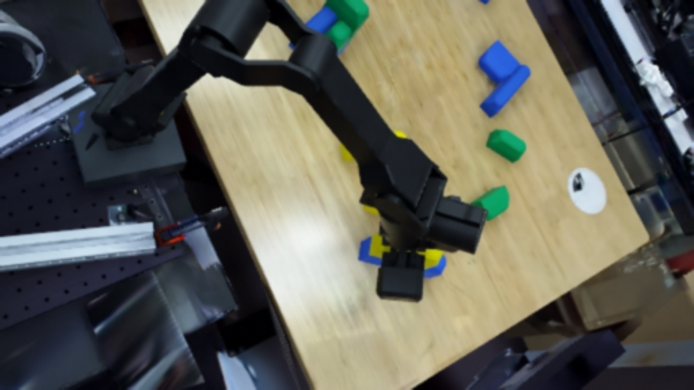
Input: What's the depth to the green toy brick at (511, 142)? Tell me briefly.
Output: It's 1.066 meters away.
Input: What's the depth to pixel (461, 117)? Tell me briefly.
Output: I'd say 1.090 meters.
Input: How far away from the viewer does the short blue brick at (495, 69) sit? Tell me briefly.
Output: 1.116 meters, roughly.
Input: At what distance from the camera does the white disc at (587, 202) appear? Tell me briefly.
Output: The camera is 1.145 meters from the white disc at (587, 202).
